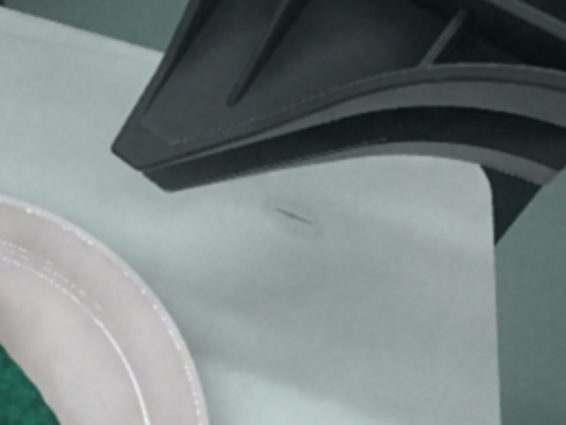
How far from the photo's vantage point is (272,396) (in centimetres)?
22.7

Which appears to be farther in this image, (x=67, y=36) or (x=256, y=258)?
(x=67, y=36)

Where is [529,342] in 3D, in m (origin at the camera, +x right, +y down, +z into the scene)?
(0.423, 0.231, 1.312)

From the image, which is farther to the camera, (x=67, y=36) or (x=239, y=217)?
(x=67, y=36)

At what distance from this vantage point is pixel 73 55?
0.319 m

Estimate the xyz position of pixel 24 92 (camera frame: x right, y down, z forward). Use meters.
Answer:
(-0.112, -0.053, 0.294)

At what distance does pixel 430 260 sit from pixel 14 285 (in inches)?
6.31

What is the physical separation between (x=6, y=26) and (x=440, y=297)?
0.229 metres

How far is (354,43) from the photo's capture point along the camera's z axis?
0.612 feet

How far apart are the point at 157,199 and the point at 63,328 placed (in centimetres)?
7.2

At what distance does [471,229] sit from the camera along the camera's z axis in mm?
307

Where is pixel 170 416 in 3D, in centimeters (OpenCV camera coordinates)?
(-3.3, 6.1, 20.2)

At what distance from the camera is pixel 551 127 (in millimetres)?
210

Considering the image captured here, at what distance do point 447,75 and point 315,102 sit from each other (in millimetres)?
31

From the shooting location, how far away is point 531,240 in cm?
149.7

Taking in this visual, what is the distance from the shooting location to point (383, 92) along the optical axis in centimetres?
17.5

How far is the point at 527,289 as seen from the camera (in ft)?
4.594

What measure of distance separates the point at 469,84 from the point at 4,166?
17.7cm

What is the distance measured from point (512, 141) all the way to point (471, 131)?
0.011 metres

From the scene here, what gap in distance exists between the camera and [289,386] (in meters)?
0.231

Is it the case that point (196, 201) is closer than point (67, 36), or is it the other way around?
point (196, 201)
